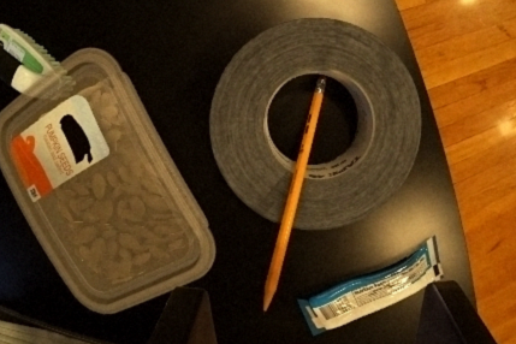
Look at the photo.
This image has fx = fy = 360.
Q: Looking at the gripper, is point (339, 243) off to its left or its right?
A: right
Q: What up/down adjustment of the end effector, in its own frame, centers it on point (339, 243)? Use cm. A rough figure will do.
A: down by 11 centimeters
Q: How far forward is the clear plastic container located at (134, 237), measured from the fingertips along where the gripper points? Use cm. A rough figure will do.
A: 15 centimeters
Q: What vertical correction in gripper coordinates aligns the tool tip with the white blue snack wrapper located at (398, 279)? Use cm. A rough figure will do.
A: down by 14 centimeters
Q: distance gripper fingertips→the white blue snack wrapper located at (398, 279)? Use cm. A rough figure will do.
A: 26 centimeters
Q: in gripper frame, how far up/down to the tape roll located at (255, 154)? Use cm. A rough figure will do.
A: down by 1 centimeter
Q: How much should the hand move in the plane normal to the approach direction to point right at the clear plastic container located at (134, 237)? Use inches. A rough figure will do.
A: left by 5 inches, down by 3 inches
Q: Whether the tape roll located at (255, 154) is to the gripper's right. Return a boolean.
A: false
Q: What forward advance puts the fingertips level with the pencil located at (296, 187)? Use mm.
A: 167 millimeters
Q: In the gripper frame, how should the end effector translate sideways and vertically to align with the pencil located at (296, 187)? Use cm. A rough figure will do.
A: left by 1 centimeter, then down by 3 centimeters
